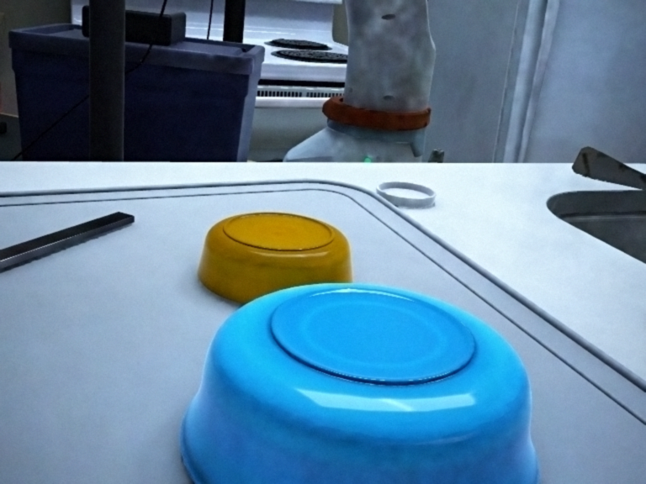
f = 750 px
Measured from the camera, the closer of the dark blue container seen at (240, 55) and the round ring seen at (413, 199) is the round ring.
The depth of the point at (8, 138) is 1.376 m.
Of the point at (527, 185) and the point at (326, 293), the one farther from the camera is the point at (527, 185).
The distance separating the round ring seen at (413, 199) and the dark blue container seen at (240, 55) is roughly 0.585 m.
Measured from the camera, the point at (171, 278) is 0.360 m away.
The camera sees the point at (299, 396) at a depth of 0.202 m.
